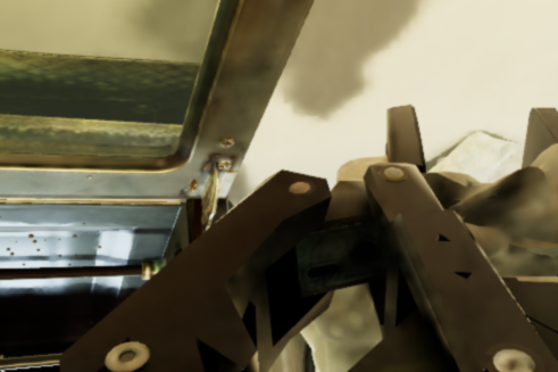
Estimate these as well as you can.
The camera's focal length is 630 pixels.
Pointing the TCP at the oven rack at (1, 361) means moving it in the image down.
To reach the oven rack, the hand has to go left.
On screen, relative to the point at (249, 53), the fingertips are lower.
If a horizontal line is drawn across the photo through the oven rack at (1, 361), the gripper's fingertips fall above it.
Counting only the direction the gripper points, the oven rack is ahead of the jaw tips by 3.0 centimetres.
